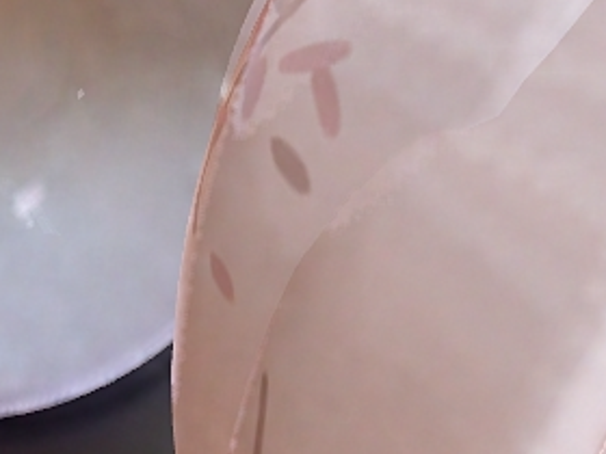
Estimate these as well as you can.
nearer to lens (the floral bowl at pixel (x=394, y=46) / the spot at pixel (x=148, y=148)) ... the floral bowl at pixel (x=394, y=46)
nearer to lens (the spot at pixel (x=234, y=327) / the spot at pixel (x=455, y=420)) ... the spot at pixel (x=455, y=420)
nearer to lens (the spot at pixel (x=475, y=33) / the spot at pixel (x=72, y=154)) ... the spot at pixel (x=475, y=33)
range to the spot at pixel (x=211, y=368) ... 10 centimetres
distance from camera to the spot at pixel (x=297, y=42) ... 10 centimetres
